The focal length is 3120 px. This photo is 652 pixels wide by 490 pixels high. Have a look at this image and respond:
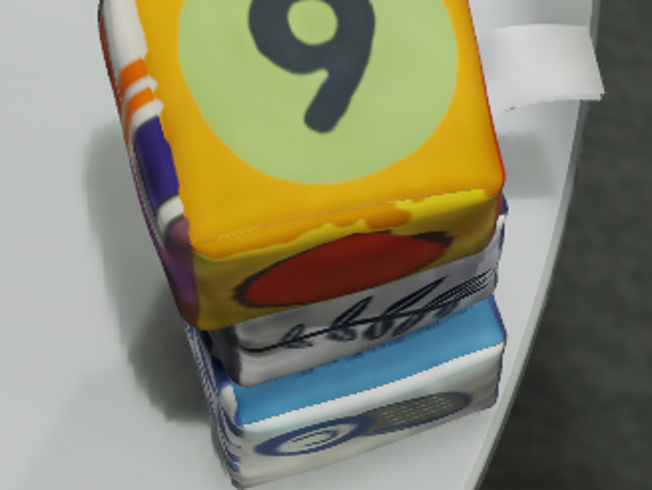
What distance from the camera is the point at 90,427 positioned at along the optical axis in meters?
0.932

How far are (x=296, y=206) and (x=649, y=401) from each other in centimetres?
100.3

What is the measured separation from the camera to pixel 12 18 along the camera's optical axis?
0.966 metres

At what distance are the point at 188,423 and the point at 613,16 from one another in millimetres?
852

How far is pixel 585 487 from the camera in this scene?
5.485ft

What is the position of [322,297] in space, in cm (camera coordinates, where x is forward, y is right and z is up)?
(76.0, -0.1, -1.3)

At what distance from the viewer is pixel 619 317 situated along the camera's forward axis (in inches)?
66.78

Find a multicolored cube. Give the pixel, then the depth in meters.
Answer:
[260, 116], 0.708 meters

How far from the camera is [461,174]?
70.5 cm

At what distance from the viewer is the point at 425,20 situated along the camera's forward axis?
28.14 inches

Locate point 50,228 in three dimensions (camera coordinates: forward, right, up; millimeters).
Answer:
(948, -83, 5)

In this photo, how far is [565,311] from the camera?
66.79 inches

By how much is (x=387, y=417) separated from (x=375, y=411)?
0.014m

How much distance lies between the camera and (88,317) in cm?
94.1
